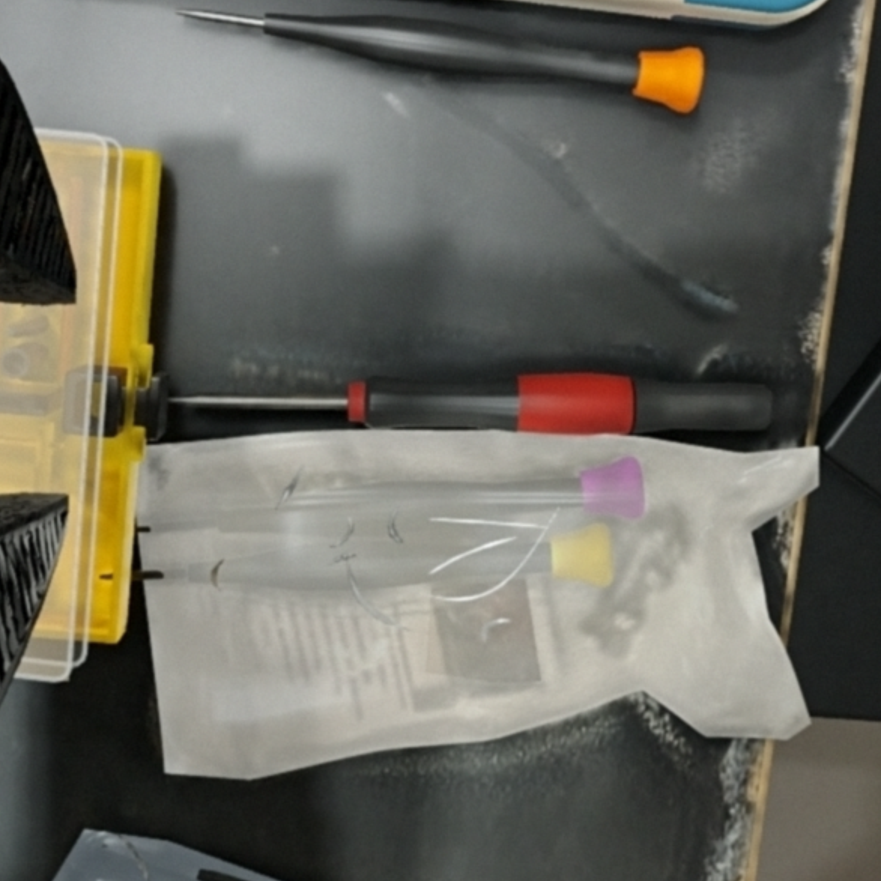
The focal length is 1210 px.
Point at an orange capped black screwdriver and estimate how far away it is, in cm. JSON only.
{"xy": [459, 44], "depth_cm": 26.6}
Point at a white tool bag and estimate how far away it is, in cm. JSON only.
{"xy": [271, 650], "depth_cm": 28.0}
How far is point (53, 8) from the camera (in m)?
0.27
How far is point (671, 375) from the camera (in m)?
0.28
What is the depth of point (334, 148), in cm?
27.8
